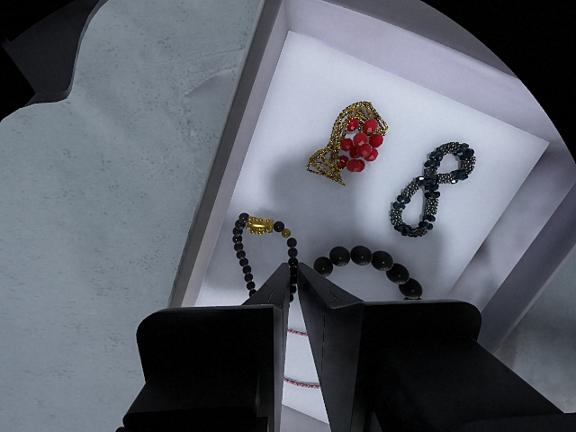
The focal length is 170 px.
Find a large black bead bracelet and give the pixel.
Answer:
(406, 285)

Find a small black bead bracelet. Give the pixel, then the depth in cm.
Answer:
[256,227], 9.4 cm

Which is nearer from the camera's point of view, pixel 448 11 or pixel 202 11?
pixel 448 11

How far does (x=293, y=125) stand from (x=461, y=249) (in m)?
0.16

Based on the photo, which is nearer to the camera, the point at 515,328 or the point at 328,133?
the point at 328,133

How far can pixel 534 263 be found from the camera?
10.1 centimetres

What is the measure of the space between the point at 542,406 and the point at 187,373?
64 millimetres

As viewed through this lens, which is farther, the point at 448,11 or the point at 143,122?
the point at 143,122

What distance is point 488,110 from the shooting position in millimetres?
111

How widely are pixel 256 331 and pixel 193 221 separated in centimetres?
8.6

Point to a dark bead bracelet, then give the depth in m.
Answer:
[429, 175], 0.114 m

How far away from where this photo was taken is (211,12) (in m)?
0.12

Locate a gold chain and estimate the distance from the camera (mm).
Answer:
(362,148), 108 mm

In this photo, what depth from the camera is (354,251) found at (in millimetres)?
126

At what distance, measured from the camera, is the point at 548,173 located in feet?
0.36

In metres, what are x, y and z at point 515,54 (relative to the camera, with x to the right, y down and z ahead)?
(0.013, -0.009, 0.010)

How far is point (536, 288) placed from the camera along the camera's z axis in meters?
0.10

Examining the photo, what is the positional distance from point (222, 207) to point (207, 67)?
0.10 m

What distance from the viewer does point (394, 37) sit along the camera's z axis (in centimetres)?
9.5

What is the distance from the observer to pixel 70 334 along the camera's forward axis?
18.0 centimetres

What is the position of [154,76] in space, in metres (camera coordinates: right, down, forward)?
(-0.103, -0.107, 0.132)
